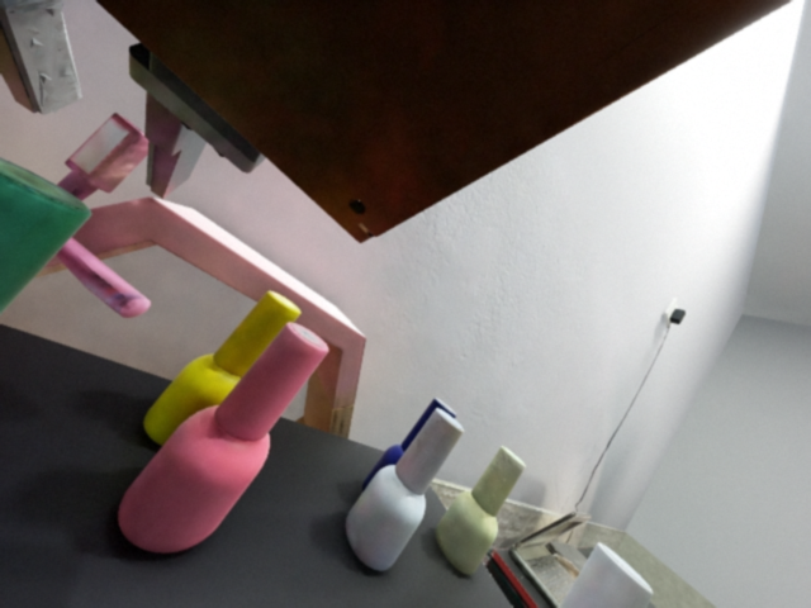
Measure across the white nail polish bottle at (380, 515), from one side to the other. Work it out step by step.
Physical size ≈ 3.2 cm
Edges: (357, 499), (411, 536)
Apparent size = √((411 − 357)² + (536 − 499)²) = 65 px
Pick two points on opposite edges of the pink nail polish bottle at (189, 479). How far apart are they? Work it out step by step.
Physical size ≈ 3.1 cm
Edges: (156, 453), (229, 511)
Apparent size = √((229 − 156)² + (511 − 453)²) = 93 px
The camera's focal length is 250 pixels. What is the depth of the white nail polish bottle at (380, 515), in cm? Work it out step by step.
Distance from the camera = focal length × physical size ÷ apparent size = 250 × 3.2 ÷ 65 = 12.3 cm
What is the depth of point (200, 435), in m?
0.080
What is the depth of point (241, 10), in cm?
3.9
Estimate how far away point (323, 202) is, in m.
0.066
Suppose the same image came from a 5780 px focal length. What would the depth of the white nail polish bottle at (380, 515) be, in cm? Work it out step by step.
Distance from the camera = focal length × physical size ÷ apparent size = 5780 × 3.2 ÷ 65 = 284.6 cm
